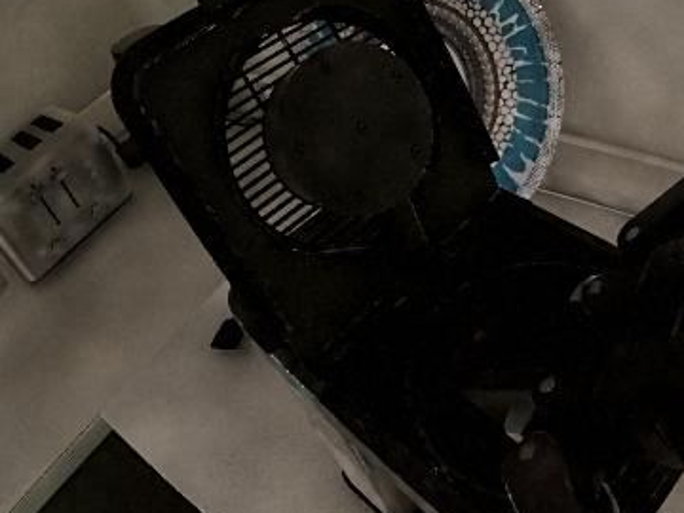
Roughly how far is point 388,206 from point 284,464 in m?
0.444

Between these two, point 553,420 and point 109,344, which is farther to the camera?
point 109,344

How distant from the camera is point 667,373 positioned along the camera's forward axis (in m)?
0.084

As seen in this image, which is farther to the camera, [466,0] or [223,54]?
[466,0]

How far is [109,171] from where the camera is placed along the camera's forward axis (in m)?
0.980

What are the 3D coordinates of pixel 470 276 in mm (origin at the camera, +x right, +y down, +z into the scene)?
(77, 12, 325)

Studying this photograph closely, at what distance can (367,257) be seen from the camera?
0.932 feet

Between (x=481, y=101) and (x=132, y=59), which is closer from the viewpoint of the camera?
(x=132, y=59)

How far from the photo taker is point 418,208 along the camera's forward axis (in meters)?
0.288

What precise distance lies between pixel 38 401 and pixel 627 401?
854mm

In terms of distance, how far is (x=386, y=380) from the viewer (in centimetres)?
29.4

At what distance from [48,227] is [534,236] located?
88.4 cm

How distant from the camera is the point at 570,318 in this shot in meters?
0.140

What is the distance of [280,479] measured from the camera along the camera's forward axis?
1.931 ft

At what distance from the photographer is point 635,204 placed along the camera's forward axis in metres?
0.697

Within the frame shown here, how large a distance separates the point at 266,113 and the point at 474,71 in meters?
0.481

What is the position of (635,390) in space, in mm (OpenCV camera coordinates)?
(55, 26, 91)

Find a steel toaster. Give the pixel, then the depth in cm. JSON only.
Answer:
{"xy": [52, 196], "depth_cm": 89.9}
